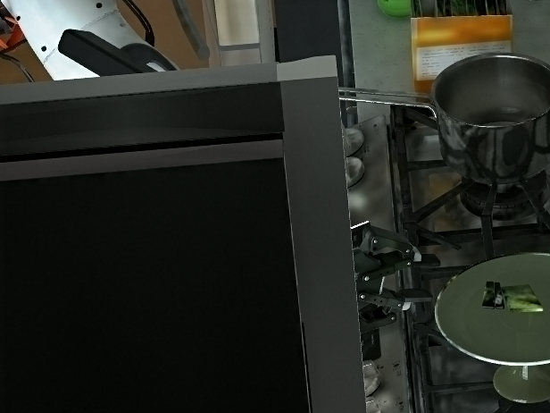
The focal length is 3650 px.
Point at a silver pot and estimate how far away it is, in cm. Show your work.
Position in the image: (515, 110)
Endpoints: (445, 68), (471, 180)
Size in pixels = sqrt((471 - 445)**2 + (180 - 68)**2) = 115 px
Actual size ~ 15.9 cm
Depth = focal length * actual size / size in pixels = 3650 * 15.9 / 115 = 504.7 cm
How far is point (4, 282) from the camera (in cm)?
320.1
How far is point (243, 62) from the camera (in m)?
5.74
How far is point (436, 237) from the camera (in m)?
4.72
